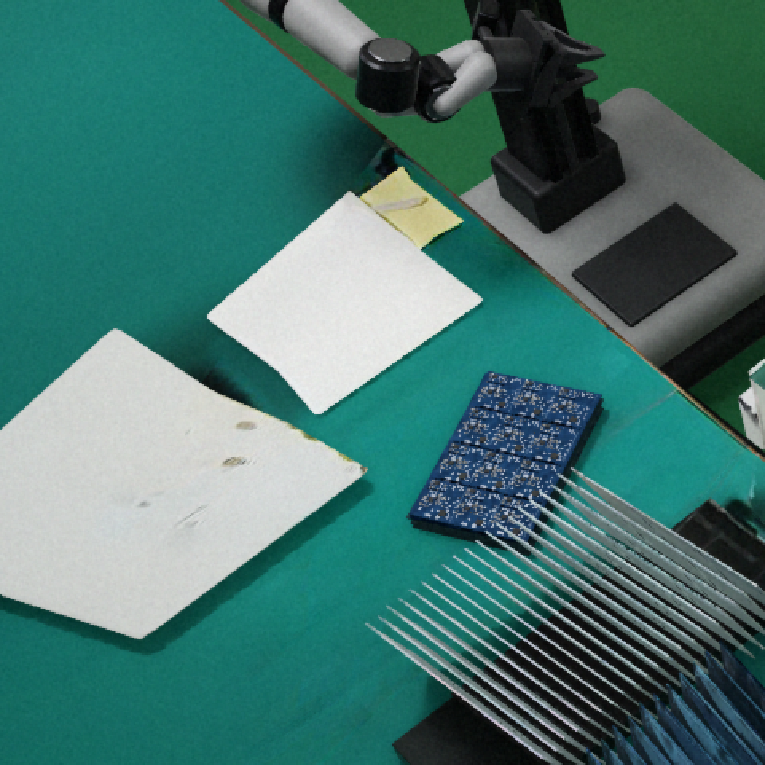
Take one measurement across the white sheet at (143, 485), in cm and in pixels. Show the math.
Real size ≈ 31.9 cm
Edges: (17, 600), (237, 401)
Apparent size = √((237 − 17)² + (600 − 401)²) = 297 px
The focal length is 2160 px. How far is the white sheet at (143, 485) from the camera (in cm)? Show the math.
Depth = focal length × real size ÷ apparent size = 2160 × 31.9 ÷ 297 = 232.0 cm
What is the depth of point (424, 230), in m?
2.511
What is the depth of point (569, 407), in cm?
226.3
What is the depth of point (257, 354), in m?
2.437
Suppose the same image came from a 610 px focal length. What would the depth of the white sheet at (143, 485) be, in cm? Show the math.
Depth = focal length × real size ÷ apparent size = 610 × 31.9 ÷ 297 = 65.5 cm
